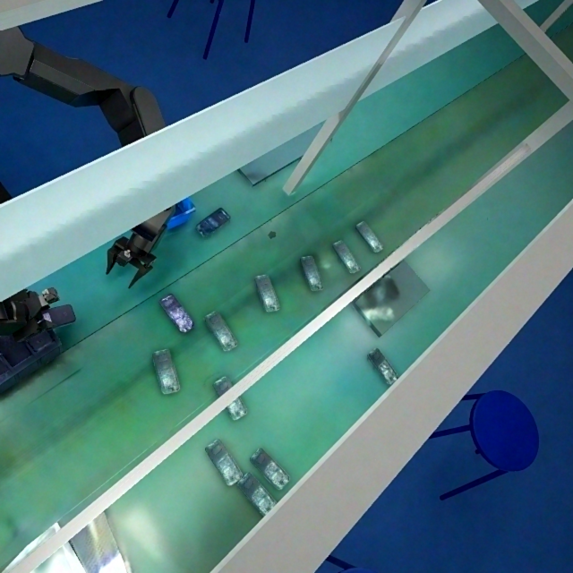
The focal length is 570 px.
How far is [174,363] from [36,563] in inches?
35.85

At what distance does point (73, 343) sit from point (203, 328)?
0.34 m

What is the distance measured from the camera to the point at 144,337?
1.51 metres

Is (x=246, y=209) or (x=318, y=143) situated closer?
(x=318, y=143)

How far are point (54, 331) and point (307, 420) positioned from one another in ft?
2.32

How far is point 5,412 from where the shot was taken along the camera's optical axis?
4.343 feet

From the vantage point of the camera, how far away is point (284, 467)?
1517 mm

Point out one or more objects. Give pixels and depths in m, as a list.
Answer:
- grey rectangular slab (382, 312): 1.802 m
- phone (392, 375): 1.735 m

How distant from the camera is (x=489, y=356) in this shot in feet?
2.54

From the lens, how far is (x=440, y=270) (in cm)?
198.9

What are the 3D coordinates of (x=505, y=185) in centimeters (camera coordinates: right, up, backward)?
(87.7, 40.3, -229.1)

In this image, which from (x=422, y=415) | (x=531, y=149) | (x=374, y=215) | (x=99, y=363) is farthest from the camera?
(x=374, y=215)

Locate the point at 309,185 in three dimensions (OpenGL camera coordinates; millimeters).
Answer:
(76, 335, -1901)

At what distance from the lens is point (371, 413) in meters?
0.68

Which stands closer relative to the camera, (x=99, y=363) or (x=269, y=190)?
(x=99, y=363)

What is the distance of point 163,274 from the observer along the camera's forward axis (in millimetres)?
1589

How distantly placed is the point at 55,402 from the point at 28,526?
276 mm

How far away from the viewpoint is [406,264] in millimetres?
1916
